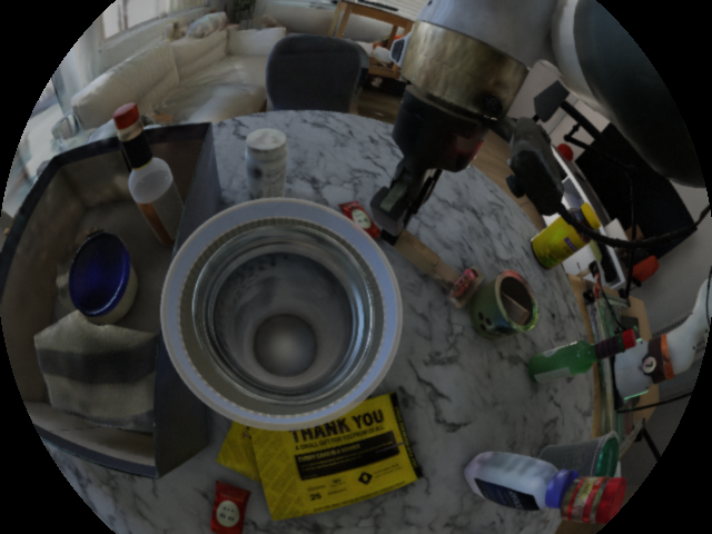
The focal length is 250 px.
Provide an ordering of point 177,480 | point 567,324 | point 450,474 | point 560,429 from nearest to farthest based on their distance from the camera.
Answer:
point 177,480 < point 450,474 < point 560,429 < point 567,324

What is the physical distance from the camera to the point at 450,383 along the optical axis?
0.859ft

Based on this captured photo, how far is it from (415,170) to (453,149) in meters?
0.035

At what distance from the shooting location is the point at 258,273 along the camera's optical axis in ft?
0.526

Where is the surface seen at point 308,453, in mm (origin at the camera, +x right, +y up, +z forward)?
(-44, -173, 182)

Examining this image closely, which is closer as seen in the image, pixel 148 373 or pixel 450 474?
pixel 148 373

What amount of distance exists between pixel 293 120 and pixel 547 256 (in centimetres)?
57.6

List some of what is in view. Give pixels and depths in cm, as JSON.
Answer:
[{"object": "round container", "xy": [319, 335], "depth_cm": 22.2}, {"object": "red capped bottle", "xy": [145, 188], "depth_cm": 16.1}, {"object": "striped cloth", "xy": [118, 386], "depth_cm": 9.7}, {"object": "white pill bottle", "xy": [263, 185], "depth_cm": 26.7}, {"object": "blue lid", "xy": [88, 282], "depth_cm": 13.7}]

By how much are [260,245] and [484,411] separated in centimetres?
32.1

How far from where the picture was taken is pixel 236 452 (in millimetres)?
170

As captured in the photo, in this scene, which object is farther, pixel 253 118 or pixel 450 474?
pixel 253 118

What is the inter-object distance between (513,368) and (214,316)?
14.83 inches

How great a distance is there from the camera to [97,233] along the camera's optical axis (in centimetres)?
15.7

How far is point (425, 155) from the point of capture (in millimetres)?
165

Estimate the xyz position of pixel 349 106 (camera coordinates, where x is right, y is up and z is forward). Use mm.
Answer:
(-29, 772, 1017)

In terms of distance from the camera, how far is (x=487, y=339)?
0.983 feet

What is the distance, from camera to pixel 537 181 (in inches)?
4.26

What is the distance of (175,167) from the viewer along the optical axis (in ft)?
0.767
